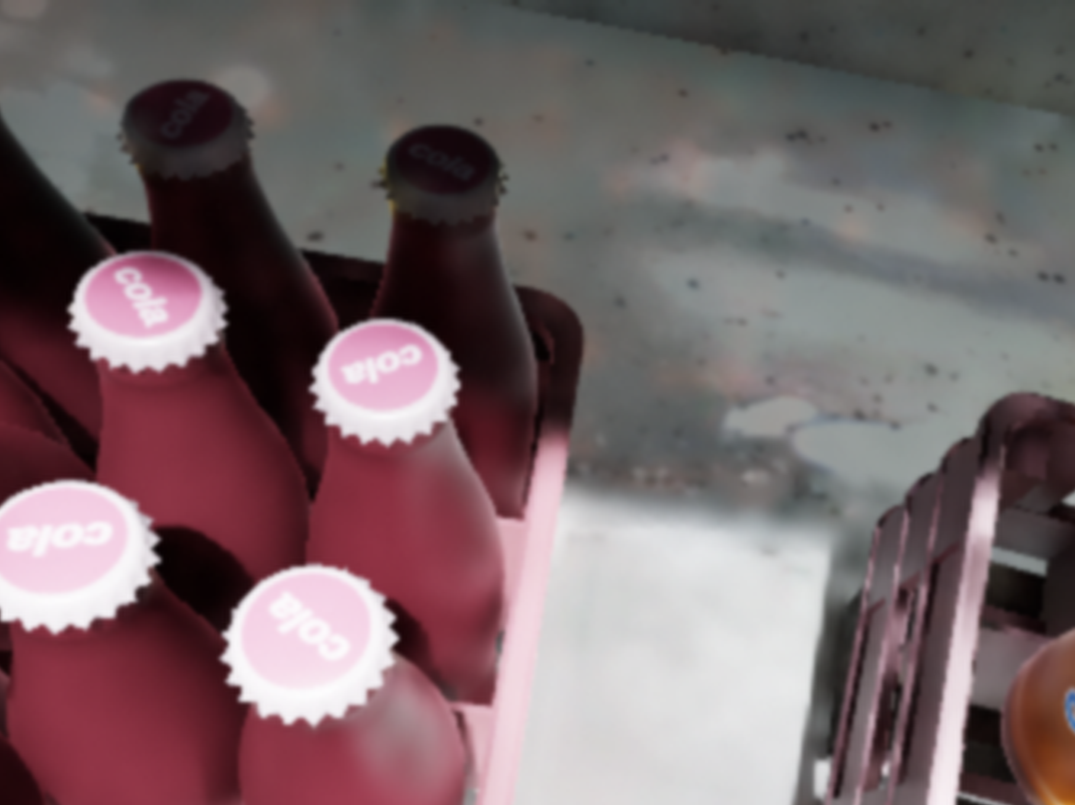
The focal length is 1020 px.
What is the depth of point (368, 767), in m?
0.209
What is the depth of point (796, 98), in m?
0.619
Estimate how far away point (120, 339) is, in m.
0.204
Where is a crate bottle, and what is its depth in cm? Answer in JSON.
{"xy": [317, 713], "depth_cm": 17.8}
